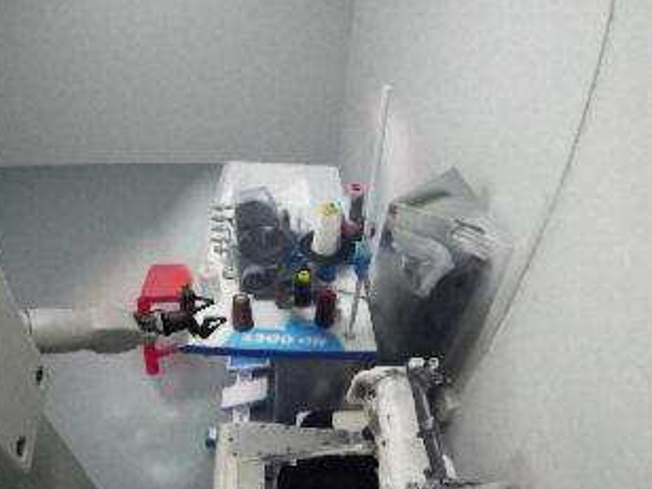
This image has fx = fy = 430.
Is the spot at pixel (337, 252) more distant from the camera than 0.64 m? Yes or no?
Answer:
Yes
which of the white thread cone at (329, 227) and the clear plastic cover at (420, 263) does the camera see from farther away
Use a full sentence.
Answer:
Seen from the camera, of the white thread cone at (329, 227) and the clear plastic cover at (420, 263) the further one is the clear plastic cover.
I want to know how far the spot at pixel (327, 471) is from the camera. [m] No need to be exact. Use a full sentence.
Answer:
The depth at the spot at pixel (327, 471) is 1.16 m.
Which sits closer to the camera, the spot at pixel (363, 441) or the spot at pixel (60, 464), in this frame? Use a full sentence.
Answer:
Comparing the spot at pixel (363, 441) with the spot at pixel (60, 464), the nearer to the camera is the spot at pixel (60, 464).
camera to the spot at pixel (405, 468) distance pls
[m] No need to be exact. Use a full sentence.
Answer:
Relative to the camera, the spot at pixel (405, 468) sits at a depth of 0.62 m.
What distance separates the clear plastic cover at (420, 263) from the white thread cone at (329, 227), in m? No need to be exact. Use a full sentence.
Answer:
A straight line from the clear plastic cover at (420, 263) to the white thread cone at (329, 227) would be 0.31 m long.
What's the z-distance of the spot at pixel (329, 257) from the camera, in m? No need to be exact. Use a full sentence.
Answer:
In camera coordinates, the spot at pixel (329, 257) has a depth of 1.01 m.
